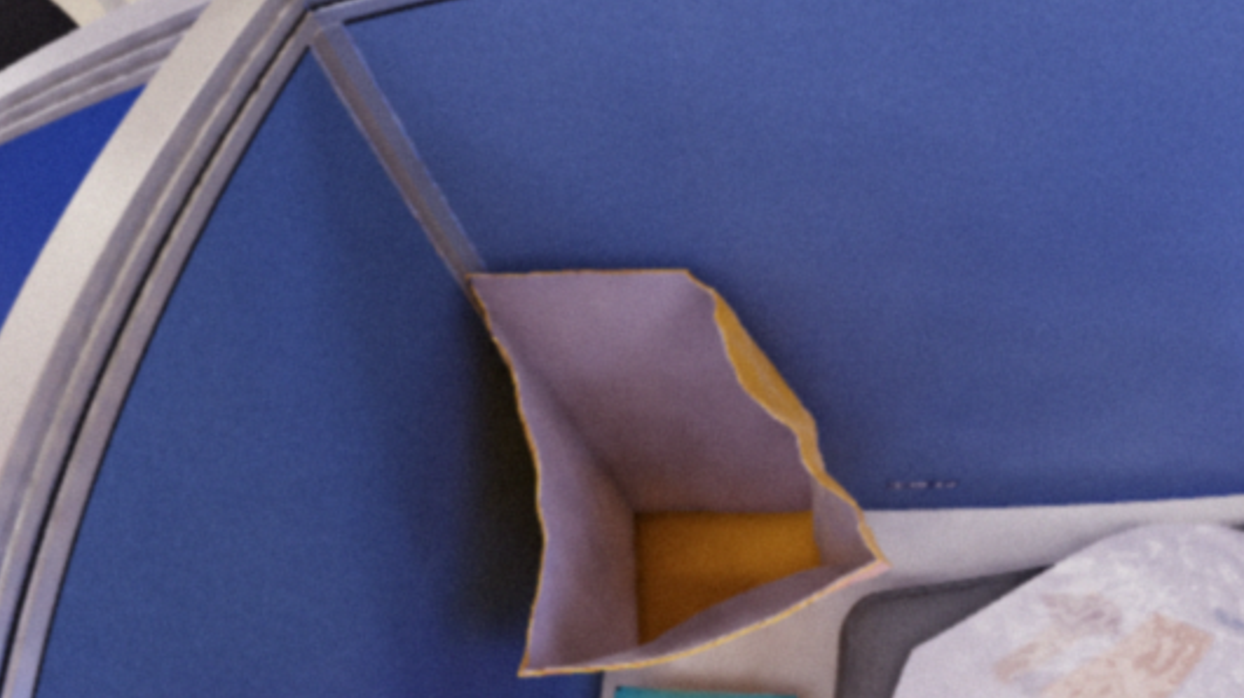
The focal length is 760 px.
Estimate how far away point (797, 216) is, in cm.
28.2
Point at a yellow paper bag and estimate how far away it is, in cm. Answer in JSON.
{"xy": [685, 387], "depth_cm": 39.2}
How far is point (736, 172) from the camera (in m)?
0.265
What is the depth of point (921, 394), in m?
0.388
